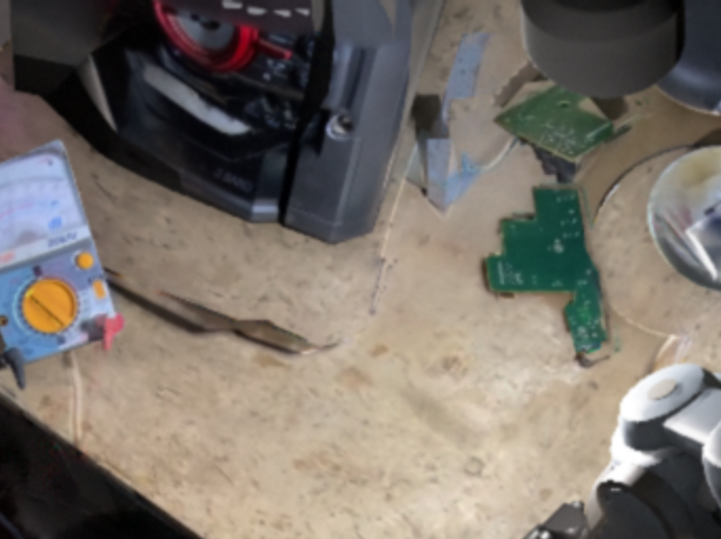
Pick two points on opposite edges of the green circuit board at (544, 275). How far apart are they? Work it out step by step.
True span ≈ 7.8 cm
Endpoints: (491, 289), (594, 263)
Span in the image = √((594 - 491)² + (289 - 263)²) = 106 px
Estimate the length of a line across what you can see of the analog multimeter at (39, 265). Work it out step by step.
True span ≈ 13.9 cm
Endpoints: (0, 162), (71, 349)
Span in the image = √((71 - 0)² + (349 - 162)²) = 200 px
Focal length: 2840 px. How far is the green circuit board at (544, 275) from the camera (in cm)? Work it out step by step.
Depth = focal length · true span / span in the image = 2840 · 7.8 / 106 = 209.0 cm
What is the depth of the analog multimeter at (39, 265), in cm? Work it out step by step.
Depth = focal length · true span / span in the image = 2840 · 13.9 / 200 = 197.4 cm
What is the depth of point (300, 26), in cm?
189.3
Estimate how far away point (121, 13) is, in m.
1.969
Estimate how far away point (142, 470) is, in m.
1.962
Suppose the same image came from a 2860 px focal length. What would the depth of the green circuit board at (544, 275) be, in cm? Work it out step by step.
Depth = focal length · true span / span in the image = 2860 · 7.8 / 106 = 210.5 cm
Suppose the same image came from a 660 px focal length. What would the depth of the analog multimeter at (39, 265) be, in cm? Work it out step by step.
Depth = focal length · true span / span in the image = 660 · 13.9 / 200 = 45.9 cm
